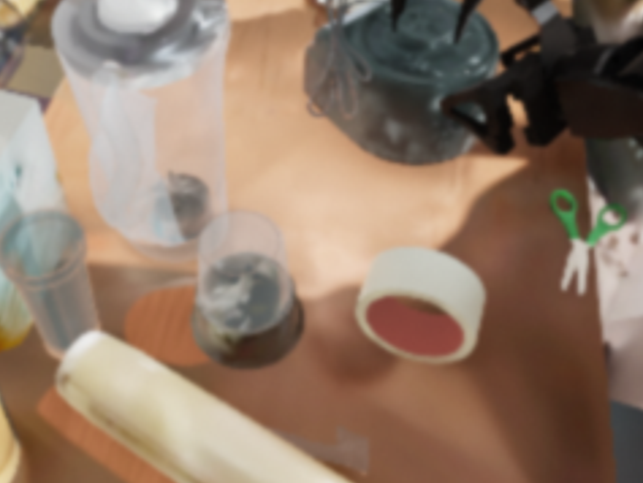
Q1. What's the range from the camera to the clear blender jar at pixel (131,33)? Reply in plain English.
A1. The clear blender jar at pixel (131,33) appears at a camera distance of 61.5cm.

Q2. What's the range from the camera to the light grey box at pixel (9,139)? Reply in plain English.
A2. The light grey box at pixel (9,139) appears at a camera distance of 65.2cm.

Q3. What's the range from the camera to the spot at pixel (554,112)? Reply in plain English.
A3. The spot at pixel (554,112) appears at a camera distance of 73.5cm.

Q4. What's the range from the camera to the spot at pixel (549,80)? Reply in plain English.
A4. The spot at pixel (549,80) appears at a camera distance of 72.2cm.

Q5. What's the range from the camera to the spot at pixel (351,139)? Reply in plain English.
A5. The spot at pixel (351,139) appears at a camera distance of 87.8cm.

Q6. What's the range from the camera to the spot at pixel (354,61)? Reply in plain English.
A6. The spot at pixel (354,61) appears at a camera distance of 81.3cm.

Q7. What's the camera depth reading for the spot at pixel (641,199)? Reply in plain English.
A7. The range from the camera to the spot at pixel (641,199) is 126.5cm.

